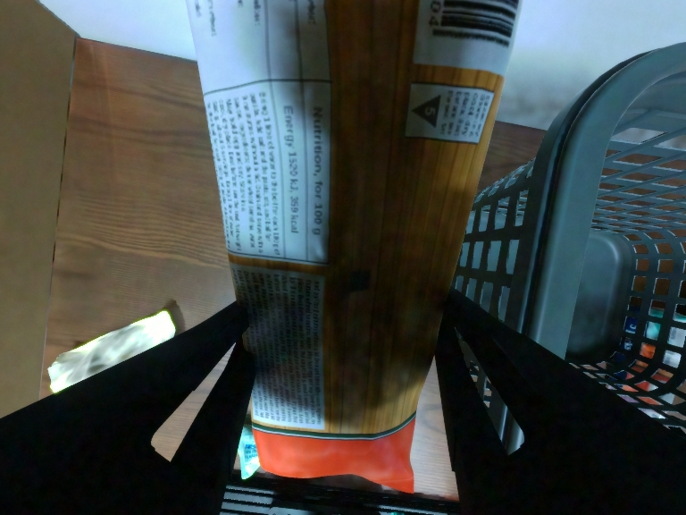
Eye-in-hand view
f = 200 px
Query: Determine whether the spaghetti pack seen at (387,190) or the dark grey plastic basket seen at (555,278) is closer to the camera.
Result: the spaghetti pack
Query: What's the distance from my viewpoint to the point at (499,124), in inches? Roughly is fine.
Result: 15 inches
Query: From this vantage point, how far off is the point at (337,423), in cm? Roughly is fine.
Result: 9 centimetres
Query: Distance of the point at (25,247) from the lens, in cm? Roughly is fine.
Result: 33 centimetres
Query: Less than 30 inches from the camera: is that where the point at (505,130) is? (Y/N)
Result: Y
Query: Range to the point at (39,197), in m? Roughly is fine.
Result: 0.34 metres
